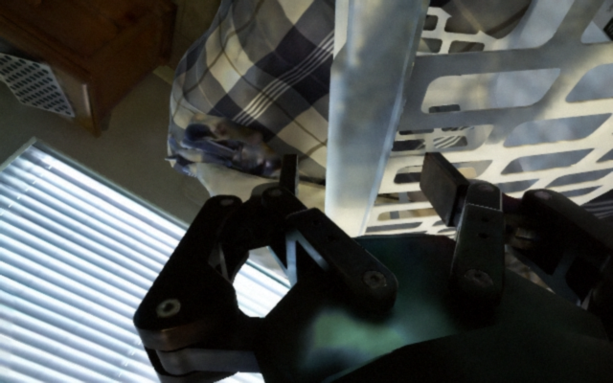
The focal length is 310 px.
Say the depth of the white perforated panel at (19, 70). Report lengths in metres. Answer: 1.126 meters.
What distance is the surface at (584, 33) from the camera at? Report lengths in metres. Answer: 0.315 meters.
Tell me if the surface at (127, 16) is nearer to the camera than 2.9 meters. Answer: Yes.
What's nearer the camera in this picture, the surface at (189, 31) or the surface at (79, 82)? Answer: The surface at (79, 82).
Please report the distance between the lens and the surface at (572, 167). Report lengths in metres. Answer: 0.217 meters.
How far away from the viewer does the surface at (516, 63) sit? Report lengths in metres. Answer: 0.137 meters.
